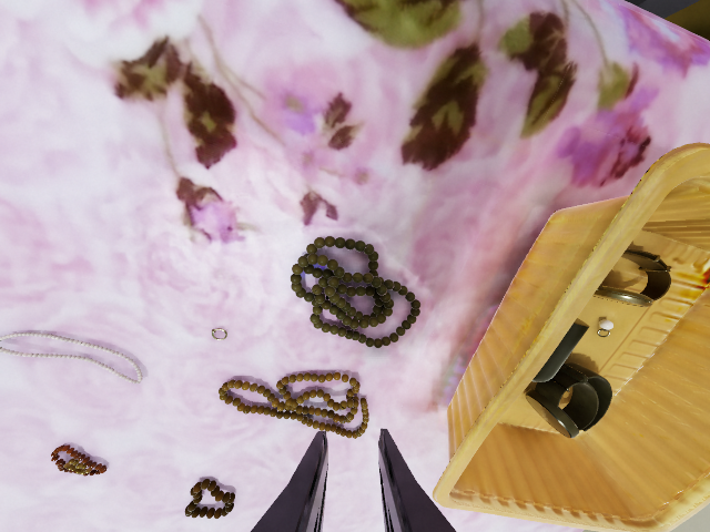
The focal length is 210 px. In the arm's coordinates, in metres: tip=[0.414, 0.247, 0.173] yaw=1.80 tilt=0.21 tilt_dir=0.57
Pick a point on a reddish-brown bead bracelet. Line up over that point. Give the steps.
Reddish-brown bead bracelet: pixel (70, 464)
Going straight down, the gripper lands at: (347, 333)
Gap right in the image ≈ -0.289 m
Gap up in the image ≈ -0.150 m
Image right, in the arm's axes = (cos(yaw), sin(yaw)) = (cos(1.80), sin(1.80)) = (-0.227, 0.974)
Image up, in the arm's axes = (-sin(yaw), cos(yaw)) = (-0.974, -0.227)
Move = gap right · image right + gap up · image up = -0.289 · (-0.227, 0.974) + (-0.150) · (-0.974, -0.227) = (0.212, -0.247) m
Goal = tip + move = (0.414, 0.247) + (0.212, -0.247) = (0.626, 0.000) m
Distance to move = √(0.212² + (-0.247)²) = 0.326 m
Lined up before the move (within 0.02 m)? 0.326 ≥ 0.02, so no
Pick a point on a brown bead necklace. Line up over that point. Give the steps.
Brown bead necklace: pixel (296, 408)
Going straight down, the gripper lands at: (347, 333)
Gap right in the image ≈ -0.052 m
Gap up in the image ≈ -0.087 m
Image right, in the arm's axes = (cos(yaw), sin(yaw)) = (cos(1.80), sin(1.80)) = (-0.227, 0.974)
Image up, in the arm's axes = (-sin(yaw), cos(yaw)) = (-0.974, -0.227)
Move = gap right · image right + gap up · image up = -0.052 · (-0.227, 0.974) + (-0.087) · (-0.974, -0.227) = (0.097, -0.031) m
Goal = tip + move = (0.414, 0.247) + (0.097, -0.031) = (0.511, 0.216) m
Distance to move = √(0.097² + (-0.031)²) = 0.102 m
Lined up before the move (within 0.02 m)? 0.102 ≥ 0.02, so no
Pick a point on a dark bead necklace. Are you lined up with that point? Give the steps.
Dark bead necklace: pixel (375, 319)
Going straight down, the gripper lands at: (347, 333)
Gap right in the image ≈ 0.023 m
Gap up in the image ≈ 0.016 m
Image right, in the arm's axes = (cos(yaw), sin(yaw)) = (cos(1.80), sin(1.80)) = (-0.227, 0.974)
Image up, in the arm's axes = (-sin(yaw), cos(yaw)) = (-0.974, -0.227)
Move = gap right · image right + gap up · image up = 0.023 · (-0.227, 0.974) + 0.016 · (-0.974, -0.227) = (-0.021, 0.019) m
Goal = tip + move = (0.414, 0.247) + (-0.021, 0.019) = (0.393, 0.266) m
Distance to move = √((-0.021)² + 0.019²) = 0.028 m
Lined up (within 0.02 m)? 0.028 ≥ 0.02, so no
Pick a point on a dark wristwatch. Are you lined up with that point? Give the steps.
Dark wristwatch: pixel (577, 376)
Going straight down, the gripper lands at: (347, 333)
Gap right in the image ≈ 0.194 m
Gap up in the image ≈ -0.030 m
Image right, in the arm's axes = (cos(yaw), sin(yaw)) = (cos(1.80), sin(1.80)) = (-0.227, 0.974)
Image up, in the arm's axes = (-sin(yaw), cos(yaw)) = (-0.974, -0.227)
Move = gap right · image right + gap up · image up = 0.194 · (-0.227, 0.974) + (-0.030) · (-0.974, -0.227) = (-0.015, 0.196) m
Goal = tip + move = (0.414, 0.247) + (-0.015, 0.196) = (0.399, 0.443) m
Distance to move = √((-0.015)² + 0.196²) = 0.197 m
Lined up (within 0.02 m)? 0.197 ≥ 0.02, so no
